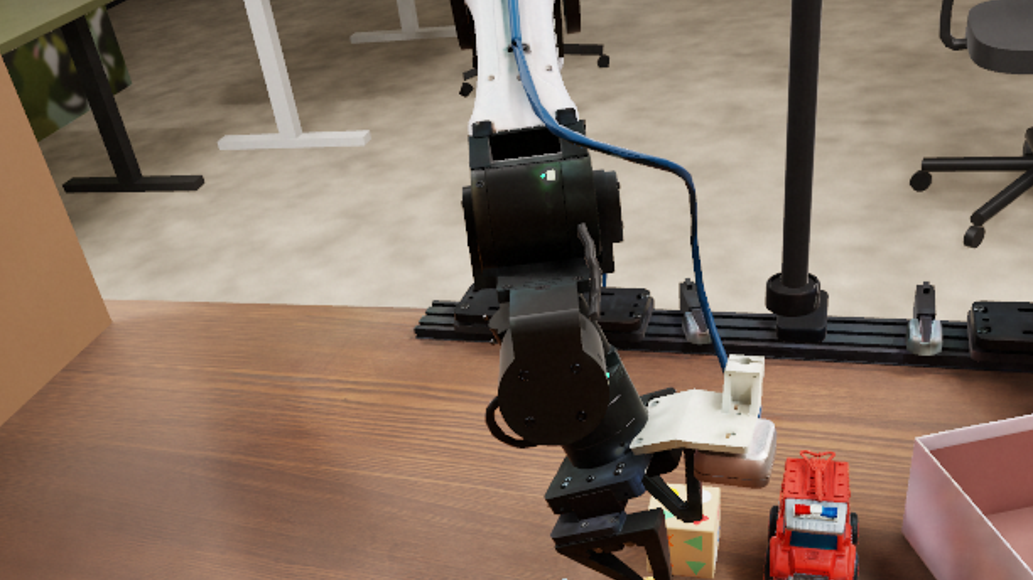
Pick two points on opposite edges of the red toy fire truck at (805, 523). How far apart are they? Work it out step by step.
True span ≈ 6.2 cm
Edge pixels: (769, 520), (858, 529)
Span in the image = √((858 − 769)² + (529 − 520)²) = 89 px
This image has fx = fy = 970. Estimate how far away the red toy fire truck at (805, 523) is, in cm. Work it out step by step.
Distance = focal length × true span ÷ span in the image = 970 × 6.2 ÷ 89 = 67.6 cm
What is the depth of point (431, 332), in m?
1.063
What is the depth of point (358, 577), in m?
0.786
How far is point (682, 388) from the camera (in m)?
0.928
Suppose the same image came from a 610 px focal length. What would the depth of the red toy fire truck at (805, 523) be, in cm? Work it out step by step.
Distance = focal length × true span ÷ span in the image = 610 × 6.2 ÷ 89 = 42.5 cm
